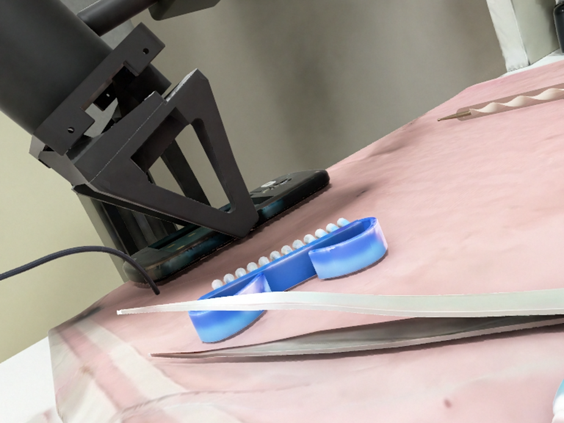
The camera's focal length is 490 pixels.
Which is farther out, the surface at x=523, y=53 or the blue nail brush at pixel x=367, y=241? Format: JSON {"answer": "surface at x=523, y=53"}
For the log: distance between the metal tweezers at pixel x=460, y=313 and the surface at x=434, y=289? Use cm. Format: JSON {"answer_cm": 3.0}
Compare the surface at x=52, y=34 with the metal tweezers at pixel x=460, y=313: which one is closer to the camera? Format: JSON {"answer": "metal tweezers at pixel x=460, y=313"}
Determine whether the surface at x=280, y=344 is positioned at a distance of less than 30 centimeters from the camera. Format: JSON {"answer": true}
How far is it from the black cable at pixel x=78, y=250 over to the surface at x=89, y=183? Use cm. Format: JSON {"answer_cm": 2.7}
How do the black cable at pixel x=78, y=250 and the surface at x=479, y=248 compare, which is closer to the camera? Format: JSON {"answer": "surface at x=479, y=248"}
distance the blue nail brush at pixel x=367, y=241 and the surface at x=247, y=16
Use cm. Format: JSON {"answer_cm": 87.2}
